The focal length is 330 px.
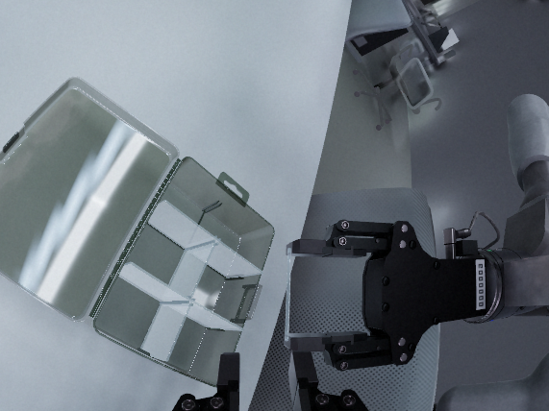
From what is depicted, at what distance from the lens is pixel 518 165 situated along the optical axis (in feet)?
1.154

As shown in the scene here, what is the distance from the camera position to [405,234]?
195 millimetres

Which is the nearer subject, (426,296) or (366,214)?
(426,296)

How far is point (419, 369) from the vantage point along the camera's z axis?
0.306m

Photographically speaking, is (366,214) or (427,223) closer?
(427,223)

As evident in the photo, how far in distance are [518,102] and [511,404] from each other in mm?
455

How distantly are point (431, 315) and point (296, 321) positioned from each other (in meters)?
0.240

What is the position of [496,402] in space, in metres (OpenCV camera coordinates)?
(0.315, 0.272, 0.325)

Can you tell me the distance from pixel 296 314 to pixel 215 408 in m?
0.323

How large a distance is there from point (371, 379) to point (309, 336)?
0.695 ft

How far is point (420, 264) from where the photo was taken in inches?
7.58

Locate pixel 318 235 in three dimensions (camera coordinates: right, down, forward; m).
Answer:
(0.063, 0.043, 0.461)

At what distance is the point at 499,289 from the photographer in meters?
0.194

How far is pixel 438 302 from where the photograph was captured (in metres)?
0.190

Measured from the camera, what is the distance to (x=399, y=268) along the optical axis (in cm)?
18.8

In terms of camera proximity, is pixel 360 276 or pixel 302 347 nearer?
pixel 302 347

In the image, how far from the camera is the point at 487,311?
7.78 inches
